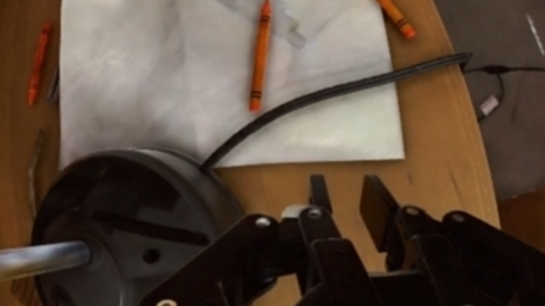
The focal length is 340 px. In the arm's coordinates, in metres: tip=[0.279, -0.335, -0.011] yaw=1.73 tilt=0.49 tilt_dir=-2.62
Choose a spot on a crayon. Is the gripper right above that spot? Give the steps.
Crayon: at (260, 62)
Going straight down, the gripper lands at: (338, 191)
Error right in the picture ≈ -0.056 m
Error up in the picture ≈ 0.089 m
Picture right, in the arm's axes = (cos(yaw), sin(yaw)) = (cos(1.73), sin(1.73)) = (-0.159, 0.987)
Picture up, in the arm's axes = (-sin(yaw), cos(yaw)) = (-0.987, -0.159)
Move = error right × picture right + error up × picture up = -0.056 × (-0.159, 0.987) + 0.089 × (-0.987, -0.159) = (-0.079, -0.069) m
New position = tip + move = (0.279, -0.335) + (-0.079, -0.069) = (0.200, -0.404) m
Length of the move = √((-0.079)² + (-0.069)²) = 0.105 m
Lined up (within 0.02 m)? 0.105 ≥ 0.02, so no
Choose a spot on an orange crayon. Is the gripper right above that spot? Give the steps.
Orange crayon: at (404, 26)
Going straight down, the gripper lands at: (338, 191)
Error right in the picture ≈ 0.050 m
Error up in the picture ≈ 0.117 m
Picture right, in the arm's axes = (cos(yaw), sin(yaw)) = (cos(1.73), sin(1.73)) = (-0.159, 0.987)
Picture up, in the arm's axes = (-sin(yaw), cos(yaw)) = (-0.987, -0.159)
Move = error right × picture right + error up × picture up = 0.050 × (-0.159, 0.987) + 0.117 × (-0.987, -0.159) = (-0.123, 0.031) m
New position = tip + move = (0.279, -0.335) + (-0.123, 0.031) = (0.156, -0.304) m
Length of the move = √((-0.123)² + 0.031²) = 0.127 m
Lined up (within 0.02 m)? 0.127 ≥ 0.02, so no
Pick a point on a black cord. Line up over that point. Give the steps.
Black cord: at (338, 90)
Going straight down, the gripper lands at: (338, 191)
Error right in the picture ≈ -0.001 m
Error up in the picture ≈ 0.064 m
Picture right, in the arm's axes = (cos(yaw), sin(yaw)) = (cos(1.73), sin(1.73)) = (-0.159, 0.987)
Picture up, in the arm's axes = (-sin(yaw), cos(yaw)) = (-0.987, -0.159)
Move = error right × picture right + error up × picture up = -0.001 × (-0.159, 0.987) + 0.064 × (-0.987, -0.159) = (-0.063, -0.011) m
New position = tip + move = (0.279, -0.335) + (-0.063, -0.011) = (0.216, -0.346) m
Length of the move = √((-0.063)² + (-0.011)²) = 0.064 m
Lined up to begin with (within 0.02 m)? 0.064 ≥ 0.02, so no
